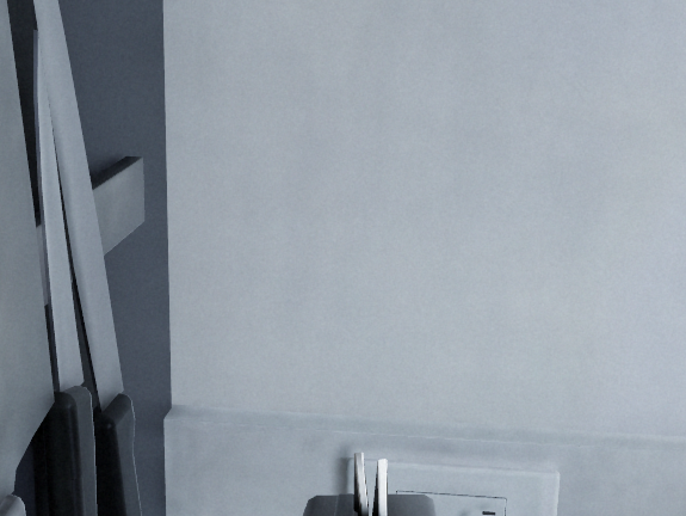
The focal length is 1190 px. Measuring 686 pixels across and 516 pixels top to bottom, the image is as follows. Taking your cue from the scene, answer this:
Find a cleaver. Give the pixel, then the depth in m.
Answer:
(7, 364), 0.442 m

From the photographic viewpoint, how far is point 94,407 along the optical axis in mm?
573

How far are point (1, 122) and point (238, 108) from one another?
0.910ft

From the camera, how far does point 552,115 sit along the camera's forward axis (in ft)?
2.215

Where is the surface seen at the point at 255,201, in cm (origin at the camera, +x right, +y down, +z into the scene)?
(-5.1, -3.3, 70.9)

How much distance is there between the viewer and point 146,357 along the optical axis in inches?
26.78

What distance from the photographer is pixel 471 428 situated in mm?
721

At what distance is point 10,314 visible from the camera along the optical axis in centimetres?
44.2

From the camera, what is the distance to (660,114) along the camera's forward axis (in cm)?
66.7

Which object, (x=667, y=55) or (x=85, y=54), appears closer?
(x=85, y=54)

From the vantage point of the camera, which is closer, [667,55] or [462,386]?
[667,55]

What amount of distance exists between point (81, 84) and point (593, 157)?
0.292 meters

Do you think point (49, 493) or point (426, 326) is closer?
point (49, 493)

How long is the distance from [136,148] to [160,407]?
0.545 feet

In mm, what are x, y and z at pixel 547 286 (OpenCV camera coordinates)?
(121, 17, 701)

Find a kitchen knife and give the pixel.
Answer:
(72, 436)

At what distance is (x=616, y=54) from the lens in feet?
2.173

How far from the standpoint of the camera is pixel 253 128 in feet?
2.291

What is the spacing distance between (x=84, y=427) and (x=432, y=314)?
0.862ft

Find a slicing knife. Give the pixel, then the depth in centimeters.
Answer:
[76, 203], 51.4 centimeters
